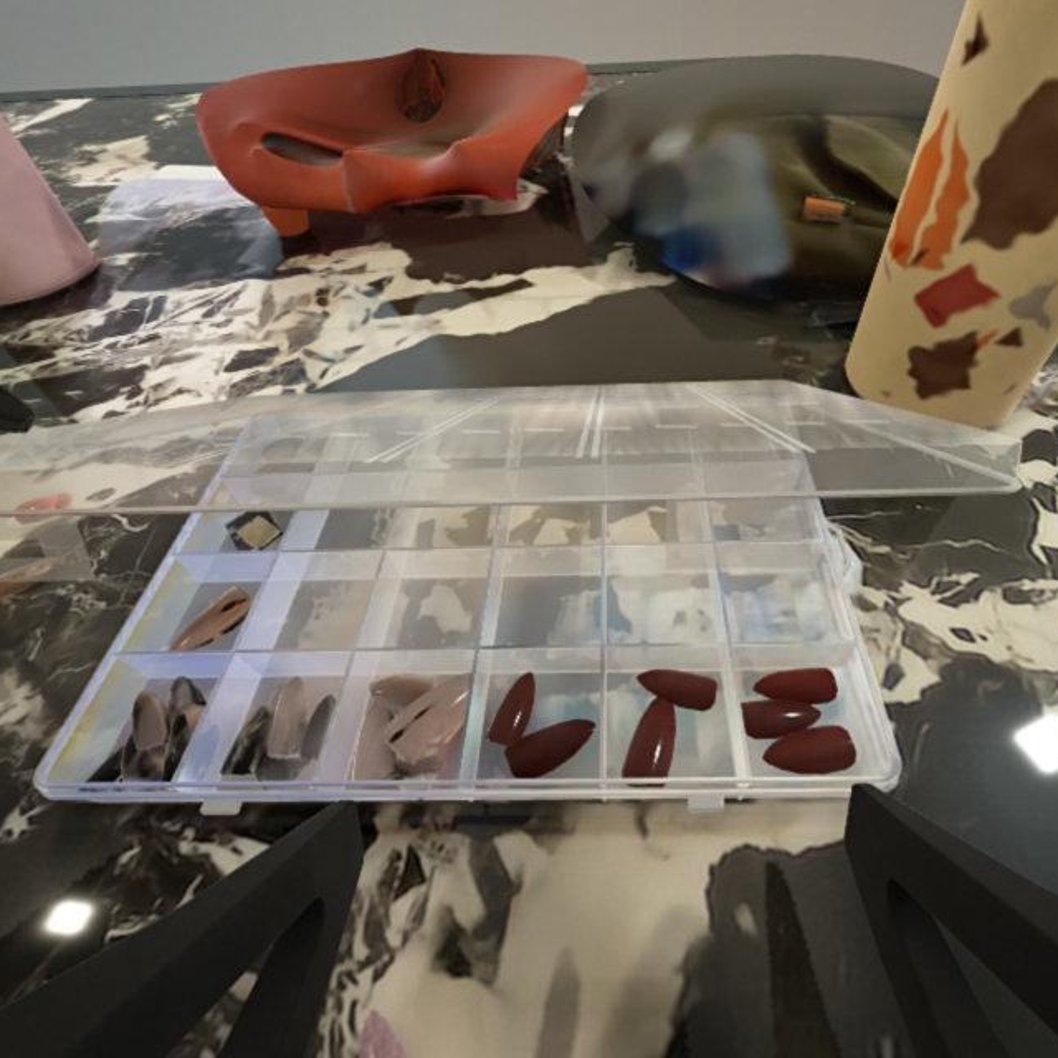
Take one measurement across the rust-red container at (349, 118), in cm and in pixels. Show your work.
Actual size ~ 20.9 cm
Opposite edges: (215, 163), (571, 106)
Apparent size = sqrt((571 - 215)**2 + (163 - 106)**2) = 361 px
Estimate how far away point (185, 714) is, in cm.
15.0
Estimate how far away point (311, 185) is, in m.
0.323
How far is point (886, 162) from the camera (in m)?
0.264
